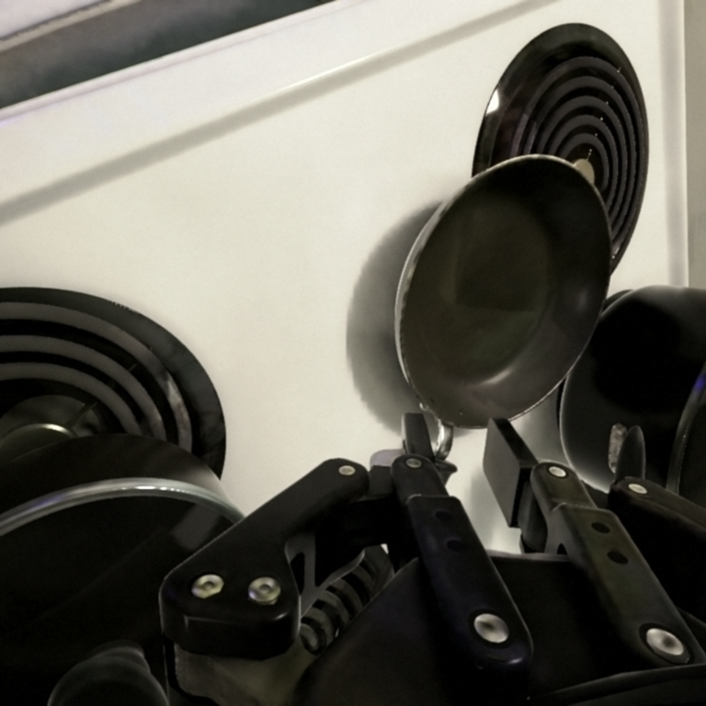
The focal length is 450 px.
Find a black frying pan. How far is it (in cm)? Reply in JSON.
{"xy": [479, 354], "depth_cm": 37.7}
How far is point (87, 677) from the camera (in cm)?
14.5
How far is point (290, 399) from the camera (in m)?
0.302
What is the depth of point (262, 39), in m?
0.243
